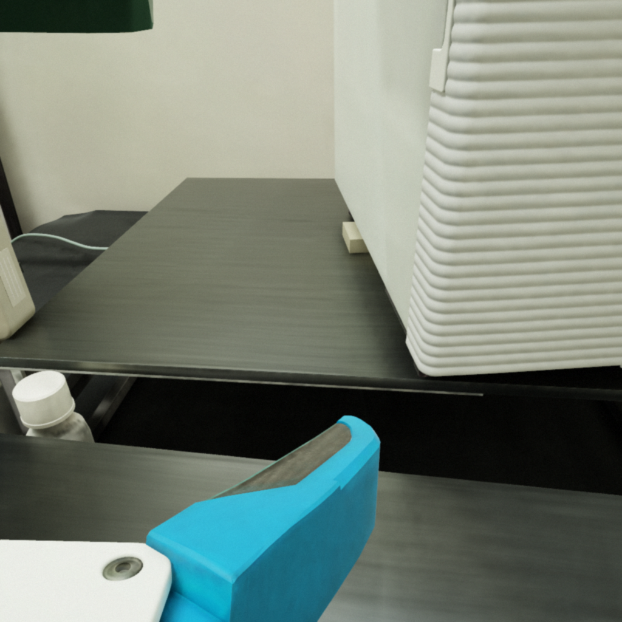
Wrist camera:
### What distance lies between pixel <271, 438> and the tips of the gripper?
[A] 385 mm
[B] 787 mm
A

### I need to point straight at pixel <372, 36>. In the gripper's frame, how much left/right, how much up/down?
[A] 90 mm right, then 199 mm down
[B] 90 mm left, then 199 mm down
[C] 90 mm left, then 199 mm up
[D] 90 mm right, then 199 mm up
D

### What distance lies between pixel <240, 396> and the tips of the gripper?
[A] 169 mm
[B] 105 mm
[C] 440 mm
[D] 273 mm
C

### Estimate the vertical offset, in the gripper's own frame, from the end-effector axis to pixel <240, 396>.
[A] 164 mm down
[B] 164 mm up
A

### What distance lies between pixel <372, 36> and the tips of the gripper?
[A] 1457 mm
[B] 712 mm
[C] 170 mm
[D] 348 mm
D

